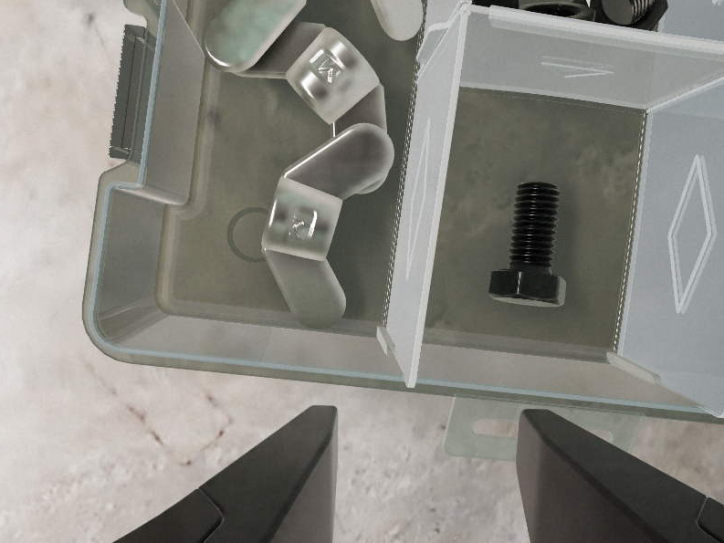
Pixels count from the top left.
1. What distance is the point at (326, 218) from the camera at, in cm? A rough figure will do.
17
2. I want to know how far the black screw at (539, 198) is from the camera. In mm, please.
181
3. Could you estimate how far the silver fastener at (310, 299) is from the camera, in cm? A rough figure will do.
18
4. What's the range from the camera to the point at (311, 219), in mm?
170
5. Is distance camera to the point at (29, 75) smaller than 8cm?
No.
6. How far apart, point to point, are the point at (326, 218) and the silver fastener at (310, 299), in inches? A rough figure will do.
1
